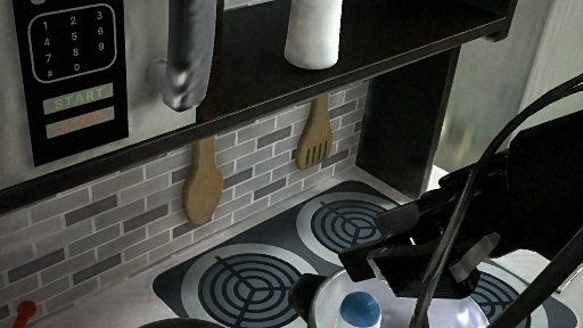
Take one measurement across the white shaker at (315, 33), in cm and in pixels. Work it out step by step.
Physical span ≈ 3.1 cm
Edge pixels: (288, 32), (339, 35)
Apparent span = √((339 − 288)² + (35 − 32)²) = 51 px
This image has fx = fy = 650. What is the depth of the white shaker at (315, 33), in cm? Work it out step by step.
Distance from the camera = focal length × physical span / apparent span = 650 × 3.1 / 51 = 39.5 cm
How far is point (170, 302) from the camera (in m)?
0.512
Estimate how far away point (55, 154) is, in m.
0.285
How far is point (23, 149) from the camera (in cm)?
27.3
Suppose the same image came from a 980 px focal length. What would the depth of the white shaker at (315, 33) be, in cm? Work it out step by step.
Distance from the camera = focal length × physical span / apparent span = 980 × 3.1 / 51 = 59.6 cm
